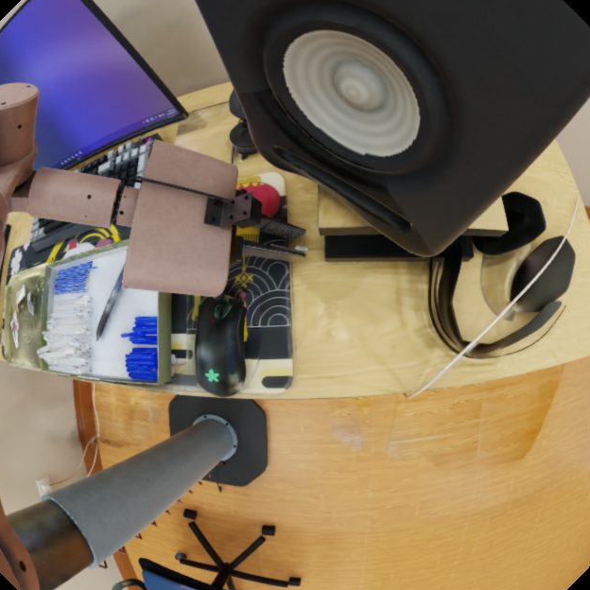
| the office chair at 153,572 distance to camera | 58 cm |
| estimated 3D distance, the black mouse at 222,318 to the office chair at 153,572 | 119 cm |
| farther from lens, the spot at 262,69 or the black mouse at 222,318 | the black mouse at 222,318 |
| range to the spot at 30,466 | 65 cm |
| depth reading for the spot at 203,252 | 24 cm |
